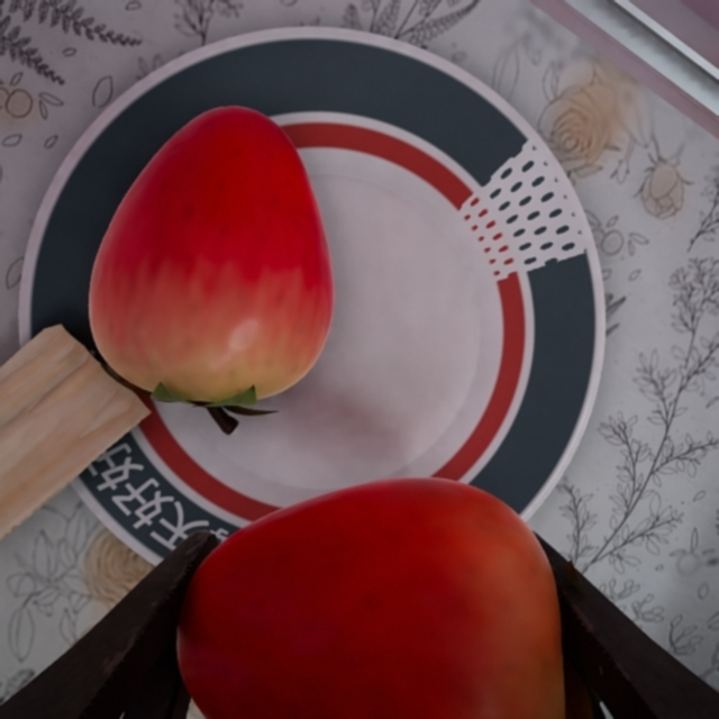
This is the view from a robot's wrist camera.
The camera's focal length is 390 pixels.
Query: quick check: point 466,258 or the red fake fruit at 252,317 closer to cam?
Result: the red fake fruit at 252,317
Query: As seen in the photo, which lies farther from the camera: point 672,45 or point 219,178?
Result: point 672,45
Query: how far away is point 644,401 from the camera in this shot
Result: 14.7 cm
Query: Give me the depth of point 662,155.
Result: 14.0 cm
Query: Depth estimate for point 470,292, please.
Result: 13.4 cm
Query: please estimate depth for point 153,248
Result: 8.0 cm
